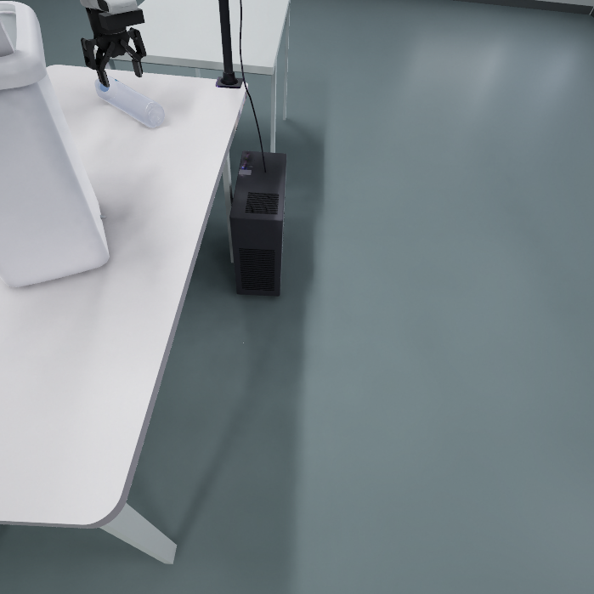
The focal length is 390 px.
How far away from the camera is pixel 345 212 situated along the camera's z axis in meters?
2.021

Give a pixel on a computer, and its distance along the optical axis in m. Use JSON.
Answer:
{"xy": [254, 189], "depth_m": 1.408}

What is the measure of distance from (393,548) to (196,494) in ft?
1.891

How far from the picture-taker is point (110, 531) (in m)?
0.671

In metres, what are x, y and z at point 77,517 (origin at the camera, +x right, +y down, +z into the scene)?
(-0.249, 0.250, 0.459)

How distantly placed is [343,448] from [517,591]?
574 millimetres

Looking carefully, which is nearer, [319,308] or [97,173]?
[97,173]

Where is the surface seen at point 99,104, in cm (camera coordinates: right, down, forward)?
(-53.4, -52.1, 106.0)

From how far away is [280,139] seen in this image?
2.435m

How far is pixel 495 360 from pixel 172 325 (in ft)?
4.323

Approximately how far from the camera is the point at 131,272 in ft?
2.273

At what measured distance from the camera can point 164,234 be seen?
75.7cm

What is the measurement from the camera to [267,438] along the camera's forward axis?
1.270m

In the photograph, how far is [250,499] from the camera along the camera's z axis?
1.159 m

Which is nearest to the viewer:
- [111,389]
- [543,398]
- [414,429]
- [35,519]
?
[35,519]

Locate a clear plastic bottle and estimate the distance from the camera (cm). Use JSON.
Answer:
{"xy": [155, 116], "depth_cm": 99.3}

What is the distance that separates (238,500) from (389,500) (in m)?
0.447

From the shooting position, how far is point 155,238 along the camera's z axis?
2.460ft

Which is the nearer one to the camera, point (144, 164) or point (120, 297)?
point (120, 297)
